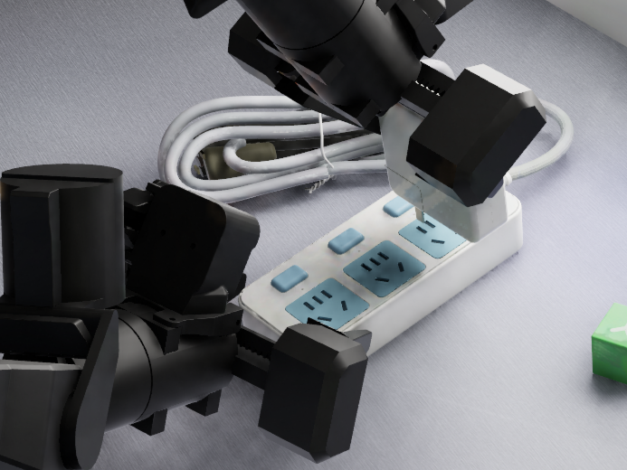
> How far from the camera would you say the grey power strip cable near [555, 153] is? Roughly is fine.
Around 44 in.
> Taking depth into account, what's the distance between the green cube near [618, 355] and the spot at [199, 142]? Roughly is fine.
Around 12 in.
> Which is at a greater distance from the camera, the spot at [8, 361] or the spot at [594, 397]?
The spot at [594, 397].
